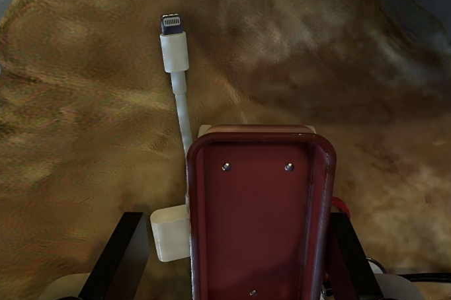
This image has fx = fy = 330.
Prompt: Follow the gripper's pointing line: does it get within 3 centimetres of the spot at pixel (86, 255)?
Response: no

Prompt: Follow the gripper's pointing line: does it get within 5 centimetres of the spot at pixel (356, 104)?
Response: no

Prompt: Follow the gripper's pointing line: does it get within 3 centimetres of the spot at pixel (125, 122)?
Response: no

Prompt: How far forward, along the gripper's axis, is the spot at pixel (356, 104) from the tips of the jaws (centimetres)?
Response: 1.7 centimetres

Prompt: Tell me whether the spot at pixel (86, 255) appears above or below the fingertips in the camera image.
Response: below

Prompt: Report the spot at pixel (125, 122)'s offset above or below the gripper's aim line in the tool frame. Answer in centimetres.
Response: 3.6 centimetres up

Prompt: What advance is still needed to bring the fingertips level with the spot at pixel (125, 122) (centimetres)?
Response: 1.6 centimetres

